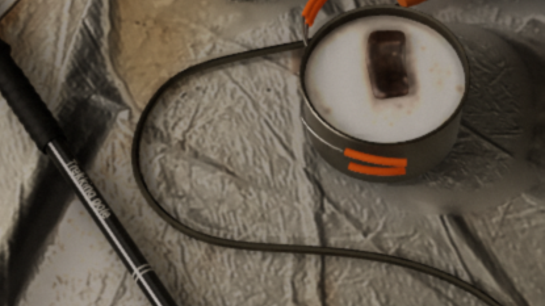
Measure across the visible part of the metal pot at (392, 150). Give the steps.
Actual span ≈ 13.5 cm
Opposite edges: (325, 161), (420, 10)
Span in pixels = √((420 − 325)² + (161 − 10)²) = 178 px
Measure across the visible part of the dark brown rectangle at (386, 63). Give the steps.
Actual span ≈ 2.9 cm
Opposite edges: (366, 66), (405, 62)
Span in pixels = √((405 − 366)² + (66 − 62)²) = 39 px
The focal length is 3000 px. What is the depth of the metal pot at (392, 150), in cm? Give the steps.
Distance = focal length × actual span ÷ span in pixels = 3000 × 13.5 ÷ 178 = 227.5 cm
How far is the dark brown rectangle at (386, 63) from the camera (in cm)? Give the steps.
Distance = focal length × actual span ÷ span in pixels = 3000 × 2.9 ÷ 39 = 223.1 cm
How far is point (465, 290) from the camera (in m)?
2.204
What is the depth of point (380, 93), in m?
2.230
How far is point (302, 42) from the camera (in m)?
2.317
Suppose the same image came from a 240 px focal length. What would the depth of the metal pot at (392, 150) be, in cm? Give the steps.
Distance = focal length × actual span ÷ span in pixels = 240 × 13.5 ÷ 178 = 18.2 cm
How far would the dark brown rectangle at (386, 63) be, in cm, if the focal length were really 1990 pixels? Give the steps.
Distance = focal length × actual span ÷ span in pixels = 1990 × 2.9 ÷ 39 = 148.0 cm
